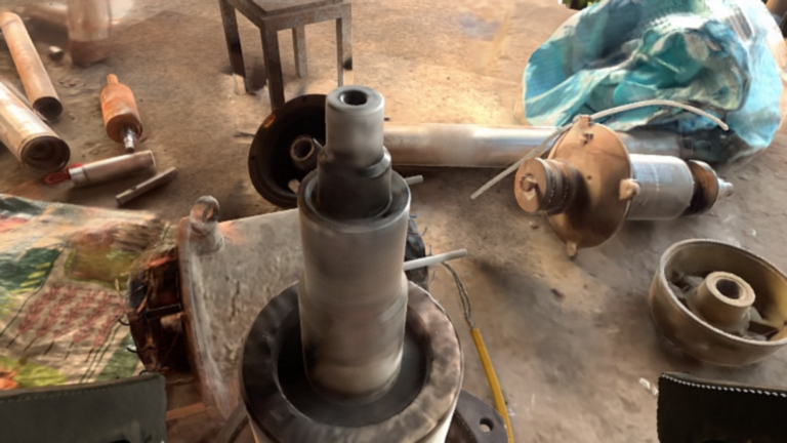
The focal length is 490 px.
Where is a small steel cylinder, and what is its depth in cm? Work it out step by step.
Position in the image: (146, 159)
Edge pixels: (45, 180), (154, 160)
Span in the image = sqrt((154 - 45)**2 + (180 - 160)**2) = 111 px
Real span ~ 24.2 cm
Distance = focal length * real span / span in the image = 490 * 24.2 / 111 = 106.8 cm
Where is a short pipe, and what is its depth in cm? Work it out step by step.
Position in the image: (130, 193)
Edge pixels: (116, 200), (177, 169)
Span in the image = sqrt((177 - 116)**2 + (200 - 169)**2) = 68 px
Real span ~ 14.5 cm
Distance = focal length * real span / span in the image = 490 * 14.5 / 68 = 104.5 cm
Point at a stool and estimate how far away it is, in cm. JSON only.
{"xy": [278, 10], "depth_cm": 108.6}
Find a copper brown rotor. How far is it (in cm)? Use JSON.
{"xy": [122, 97], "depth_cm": 123.0}
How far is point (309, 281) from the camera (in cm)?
17.5
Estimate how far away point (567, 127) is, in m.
1.02
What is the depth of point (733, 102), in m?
1.08
